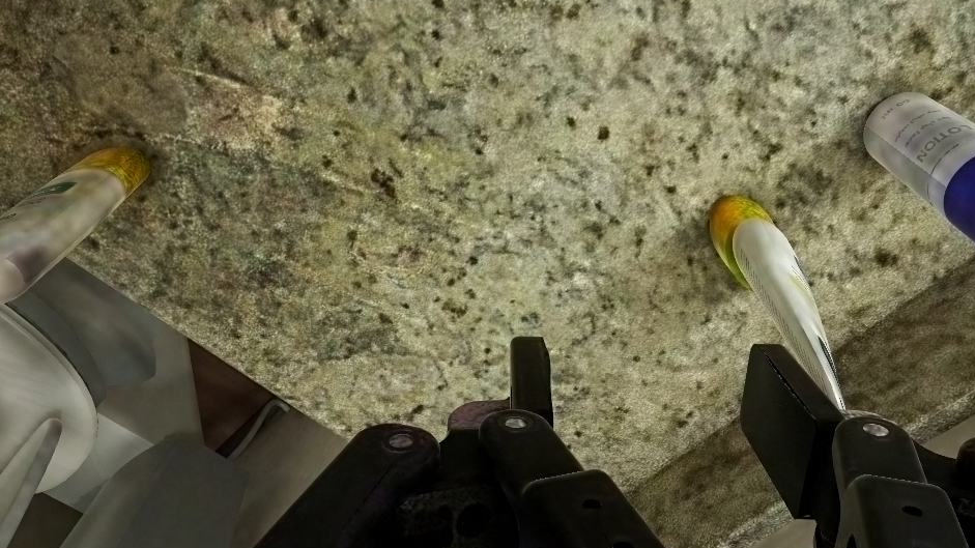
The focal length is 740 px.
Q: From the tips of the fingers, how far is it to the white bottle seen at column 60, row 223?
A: approx. 10 inches
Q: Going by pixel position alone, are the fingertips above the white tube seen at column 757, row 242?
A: no
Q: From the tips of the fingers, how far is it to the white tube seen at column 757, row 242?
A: approx. 8 inches
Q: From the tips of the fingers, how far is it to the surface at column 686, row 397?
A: approx. 12 inches
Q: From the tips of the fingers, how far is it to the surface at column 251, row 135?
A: approx. 11 inches
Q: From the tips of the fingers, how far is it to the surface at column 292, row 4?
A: approx. 10 inches
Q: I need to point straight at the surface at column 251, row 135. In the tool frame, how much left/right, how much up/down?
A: 6 inches left, then 1 inch up
